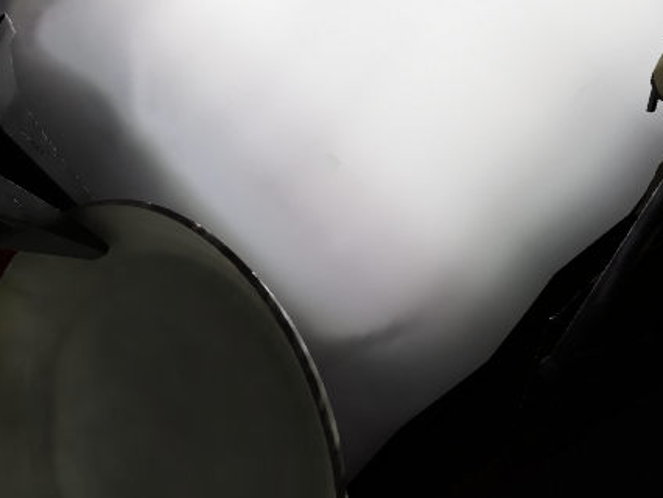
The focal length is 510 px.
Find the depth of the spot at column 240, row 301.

The spot at column 240, row 301 has a depth from the camera of 184 mm.

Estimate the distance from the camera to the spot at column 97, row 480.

The spot at column 97, row 480 lies at roughly 222 mm from the camera.

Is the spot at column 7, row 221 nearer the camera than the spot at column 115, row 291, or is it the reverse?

For the spot at column 7, row 221 versus the spot at column 115, row 291, closer to the camera is the spot at column 7, row 221.

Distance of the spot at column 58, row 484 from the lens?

The spot at column 58, row 484 has a depth from the camera of 236 mm.

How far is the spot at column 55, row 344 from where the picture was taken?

The estimated depth of the spot at column 55, row 344 from the camera is 237 mm.

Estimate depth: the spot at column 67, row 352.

From the lens, the spot at column 67, row 352 is about 234 mm away.

